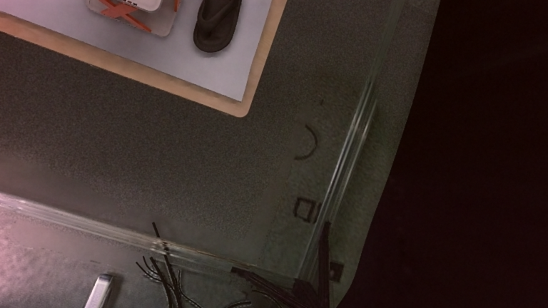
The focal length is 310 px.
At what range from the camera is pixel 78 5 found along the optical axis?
2.925ft

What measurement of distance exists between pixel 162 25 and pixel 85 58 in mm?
244

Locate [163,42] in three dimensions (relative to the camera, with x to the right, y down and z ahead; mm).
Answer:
(-332, -334, 931)

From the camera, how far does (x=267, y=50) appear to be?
100.4 cm

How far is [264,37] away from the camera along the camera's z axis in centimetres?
100.3

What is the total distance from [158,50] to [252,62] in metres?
0.287

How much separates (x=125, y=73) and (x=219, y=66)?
0.277m

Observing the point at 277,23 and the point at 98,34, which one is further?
the point at 277,23

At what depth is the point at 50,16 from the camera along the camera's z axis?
2.882 ft

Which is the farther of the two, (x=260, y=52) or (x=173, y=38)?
(x=260, y=52)

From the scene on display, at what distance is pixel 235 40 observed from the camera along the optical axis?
3.176 feet

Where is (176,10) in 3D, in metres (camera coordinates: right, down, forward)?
(-0.288, -0.425, 0.919)

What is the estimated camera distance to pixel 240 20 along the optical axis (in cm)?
97.1

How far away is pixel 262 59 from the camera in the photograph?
1002mm

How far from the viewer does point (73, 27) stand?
2.916ft
